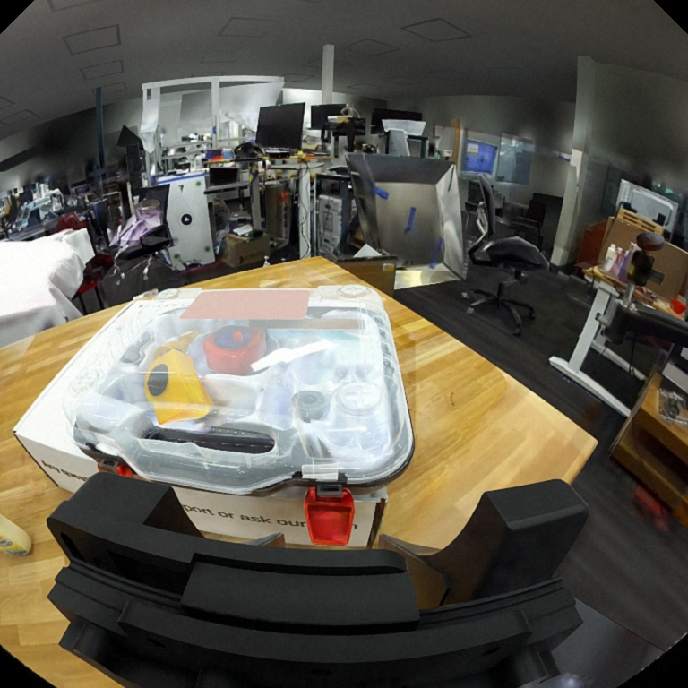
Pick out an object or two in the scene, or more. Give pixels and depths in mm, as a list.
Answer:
- clear tool case (265,361): 220 mm

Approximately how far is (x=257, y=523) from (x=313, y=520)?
96 mm

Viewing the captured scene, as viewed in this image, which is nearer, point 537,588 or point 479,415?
point 537,588

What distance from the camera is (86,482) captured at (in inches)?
1.67

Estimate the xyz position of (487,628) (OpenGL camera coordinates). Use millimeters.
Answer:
(16, -32, -23)

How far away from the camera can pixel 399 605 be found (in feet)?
0.095

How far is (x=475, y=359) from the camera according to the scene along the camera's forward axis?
55.5 centimetres

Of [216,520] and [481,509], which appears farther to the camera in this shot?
[216,520]

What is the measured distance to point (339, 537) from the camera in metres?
0.191

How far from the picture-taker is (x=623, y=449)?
35.39 inches

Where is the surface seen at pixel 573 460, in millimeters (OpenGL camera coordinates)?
(330, -168, -354)

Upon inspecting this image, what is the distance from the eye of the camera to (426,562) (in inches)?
2.83

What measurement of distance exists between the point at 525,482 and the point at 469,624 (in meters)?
0.407

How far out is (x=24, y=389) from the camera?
416mm

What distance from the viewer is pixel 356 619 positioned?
0.027m

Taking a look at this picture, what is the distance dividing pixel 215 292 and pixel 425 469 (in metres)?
0.319

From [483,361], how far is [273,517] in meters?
0.460

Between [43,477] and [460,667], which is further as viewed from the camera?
[43,477]
